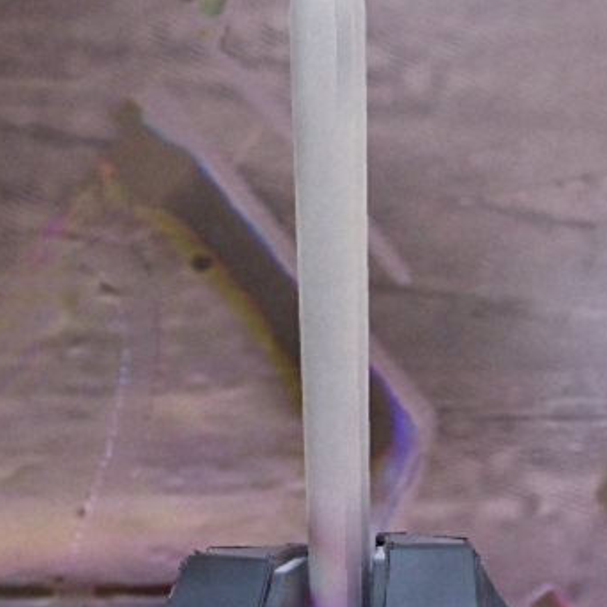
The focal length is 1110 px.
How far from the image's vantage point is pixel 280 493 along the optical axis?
193 mm

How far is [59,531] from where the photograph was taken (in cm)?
19.4

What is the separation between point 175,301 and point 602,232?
7.5 cm

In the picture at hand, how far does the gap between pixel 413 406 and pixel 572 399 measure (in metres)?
0.028

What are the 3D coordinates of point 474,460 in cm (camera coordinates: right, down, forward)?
(3.0, 2.7, 19.2)

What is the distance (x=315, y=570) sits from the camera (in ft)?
0.328

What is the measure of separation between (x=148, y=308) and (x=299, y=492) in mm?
41

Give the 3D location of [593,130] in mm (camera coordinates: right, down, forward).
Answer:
(51, -30, 191)

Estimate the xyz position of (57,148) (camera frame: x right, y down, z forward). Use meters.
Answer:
(-0.042, -0.027, 0.194)

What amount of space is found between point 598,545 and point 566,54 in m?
0.086

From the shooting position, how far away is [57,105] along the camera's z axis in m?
0.194

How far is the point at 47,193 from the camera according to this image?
19.4 centimetres

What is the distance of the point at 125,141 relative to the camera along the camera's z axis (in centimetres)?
19.4

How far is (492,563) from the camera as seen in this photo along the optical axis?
19.2cm

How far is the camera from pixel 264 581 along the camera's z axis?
3.34 inches

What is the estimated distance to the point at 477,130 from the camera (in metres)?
0.192
